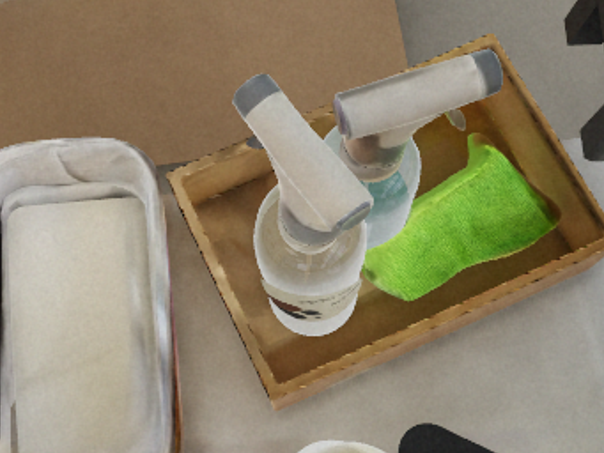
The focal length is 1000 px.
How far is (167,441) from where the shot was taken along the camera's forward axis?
0.580m

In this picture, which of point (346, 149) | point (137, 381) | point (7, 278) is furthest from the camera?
point (7, 278)

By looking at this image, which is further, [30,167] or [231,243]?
[231,243]

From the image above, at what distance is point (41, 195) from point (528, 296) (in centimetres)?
32.9

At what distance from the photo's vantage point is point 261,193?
26.69 inches

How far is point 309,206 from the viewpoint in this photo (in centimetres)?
44.6

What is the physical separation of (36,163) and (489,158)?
0.285 metres

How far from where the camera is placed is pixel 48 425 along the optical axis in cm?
60.9

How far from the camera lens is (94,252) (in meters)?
0.639

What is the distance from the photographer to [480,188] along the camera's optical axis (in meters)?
0.619

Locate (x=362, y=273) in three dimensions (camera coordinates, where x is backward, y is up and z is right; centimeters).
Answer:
(-66.4, -3.1, 3.9)

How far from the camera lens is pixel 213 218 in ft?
2.206

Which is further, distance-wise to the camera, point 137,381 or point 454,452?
point 137,381

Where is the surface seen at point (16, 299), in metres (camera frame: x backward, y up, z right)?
(-0.634, -0.048, -0.184)

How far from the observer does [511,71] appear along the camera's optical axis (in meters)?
0.639

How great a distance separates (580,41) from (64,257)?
443mm

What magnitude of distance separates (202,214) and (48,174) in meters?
0.107
